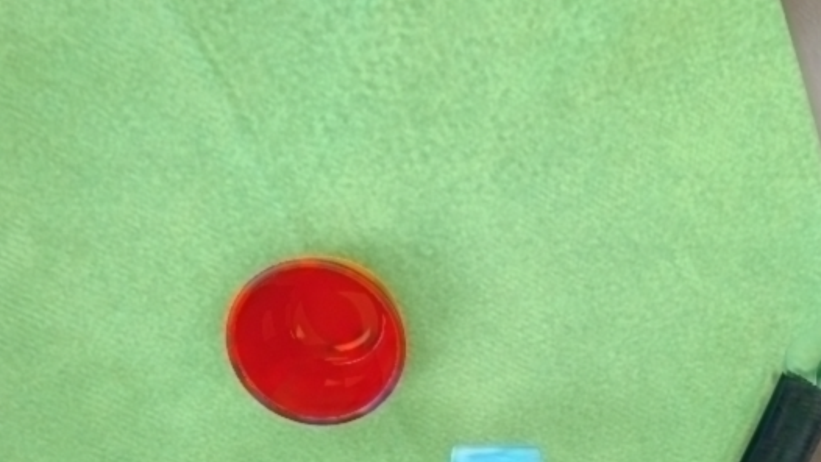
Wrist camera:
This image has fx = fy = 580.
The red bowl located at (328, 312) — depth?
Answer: I'd say 178 millimeters.
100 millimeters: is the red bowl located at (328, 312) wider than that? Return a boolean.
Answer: false
